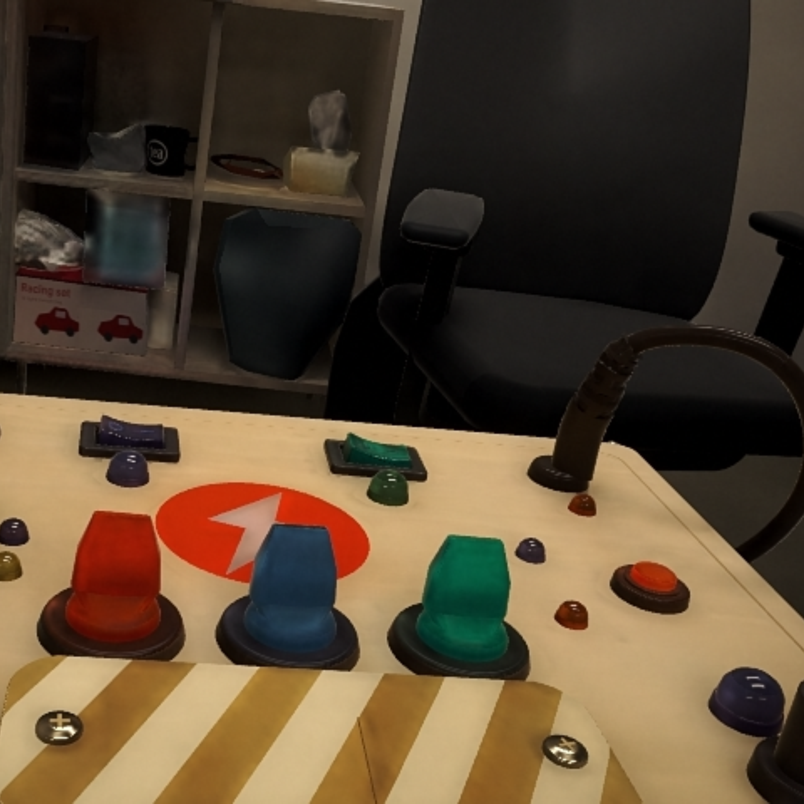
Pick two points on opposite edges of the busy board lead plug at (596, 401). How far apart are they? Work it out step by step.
Physical span ≈ 3.4 cm
Edges: (567, 473), (625, 333)
Span in the image = √((625 − 567)² + (473 − 333)²) = 152 px
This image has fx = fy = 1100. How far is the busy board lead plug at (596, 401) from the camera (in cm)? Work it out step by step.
Depth = focal length × physical span ÷ span in the image = 1100 × 3.4 ÷ 152 = 24.6 cm
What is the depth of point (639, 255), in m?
1.58
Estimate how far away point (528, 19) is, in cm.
153.9
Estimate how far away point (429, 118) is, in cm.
151.3
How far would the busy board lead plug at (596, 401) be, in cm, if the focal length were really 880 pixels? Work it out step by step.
Depth = focal length × physical span ÷ span in the image = 880 × 3.4 ÷ 152 = 19.7 cm
